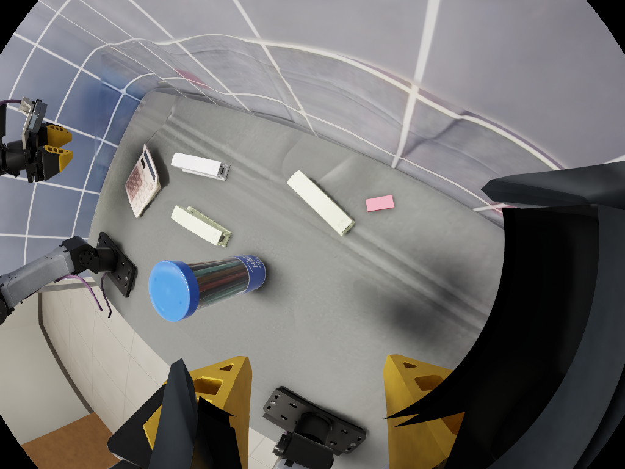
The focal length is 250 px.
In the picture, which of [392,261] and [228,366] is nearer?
[228,366]

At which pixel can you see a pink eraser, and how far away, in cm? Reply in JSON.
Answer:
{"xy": [386, 201], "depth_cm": 37.4}

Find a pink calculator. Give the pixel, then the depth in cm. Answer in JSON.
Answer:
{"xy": [140, 184], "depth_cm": 48.7}

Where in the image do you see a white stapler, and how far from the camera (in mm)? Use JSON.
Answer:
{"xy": [221, 168], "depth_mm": 429}

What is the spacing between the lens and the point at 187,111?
48.7 centimetres

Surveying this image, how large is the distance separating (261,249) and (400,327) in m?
0.271

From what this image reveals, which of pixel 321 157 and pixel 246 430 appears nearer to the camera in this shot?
pixel 246 430

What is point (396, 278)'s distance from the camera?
37.4cm

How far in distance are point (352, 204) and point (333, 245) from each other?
7.3 cm

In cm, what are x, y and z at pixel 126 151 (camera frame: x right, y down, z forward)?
(-52.4, -23.3, 53.6)

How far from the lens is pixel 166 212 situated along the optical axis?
48.2cm

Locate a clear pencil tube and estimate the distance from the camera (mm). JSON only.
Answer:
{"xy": [228, 283], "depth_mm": 302}

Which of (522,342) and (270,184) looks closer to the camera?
(522,342)

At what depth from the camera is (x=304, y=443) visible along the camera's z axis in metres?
0.270

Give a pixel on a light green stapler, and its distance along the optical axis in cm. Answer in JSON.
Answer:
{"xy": [331, 214], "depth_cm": 36.3}

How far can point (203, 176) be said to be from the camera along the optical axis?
46.3 cm

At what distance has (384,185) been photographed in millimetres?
385

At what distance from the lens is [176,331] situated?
1.529 ft

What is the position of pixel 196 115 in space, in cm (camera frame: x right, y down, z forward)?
(-26.6, -27.2, 48.0)

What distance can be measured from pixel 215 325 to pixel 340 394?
10.75 inches

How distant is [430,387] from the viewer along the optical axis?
77 mm

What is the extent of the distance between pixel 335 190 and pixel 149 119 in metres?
0.550
